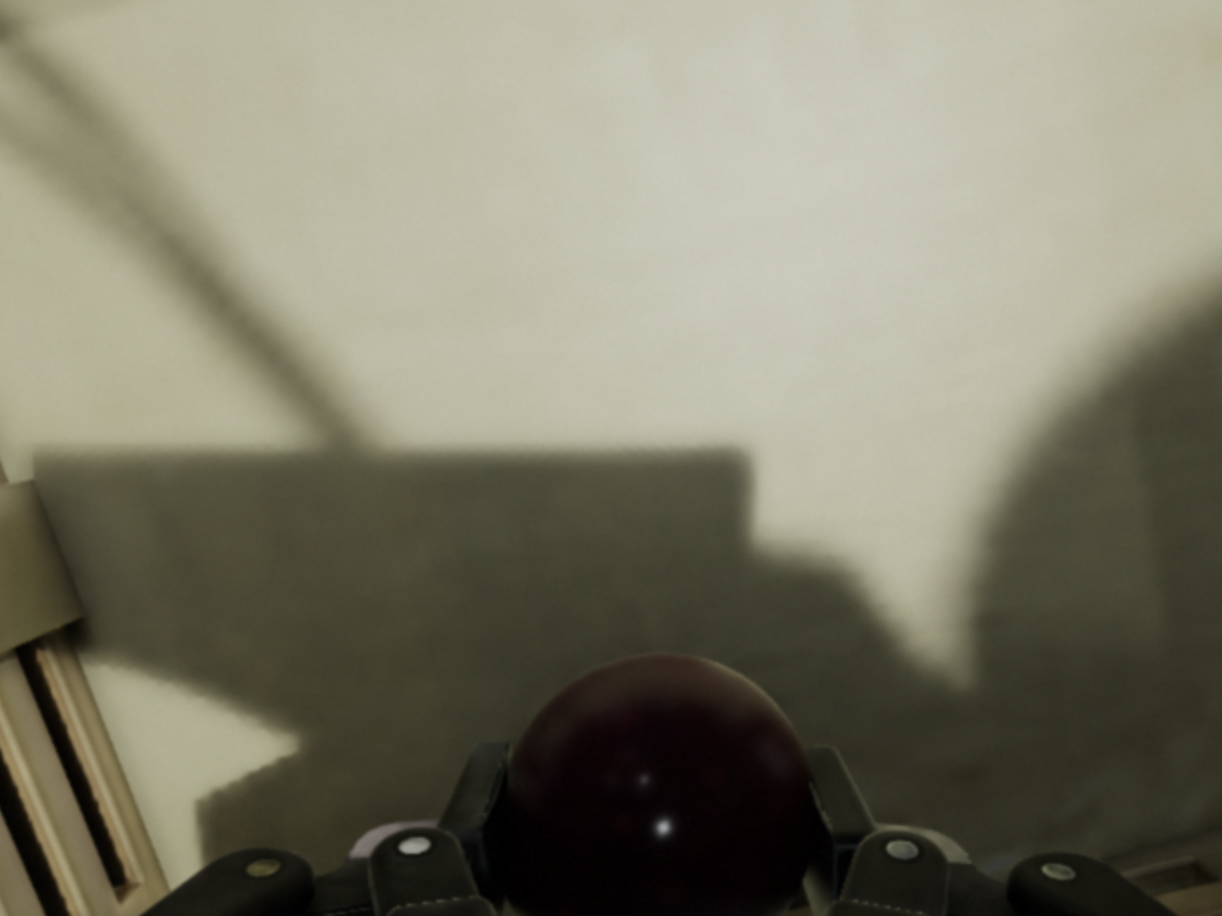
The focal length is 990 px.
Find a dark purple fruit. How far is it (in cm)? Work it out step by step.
Pixel: (617, 802)
Opposite edges: (503, 821), (811, 821)
Size in the image = 811 - 503 = 308 px
Real size ≈ 4.7 cm
Depth = focal length · real size / size in the image = 990 · 4.7 / 308 = 15.1 cm
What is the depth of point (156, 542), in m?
0.212
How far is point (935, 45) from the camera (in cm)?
19.3
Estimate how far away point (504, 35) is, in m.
0.192
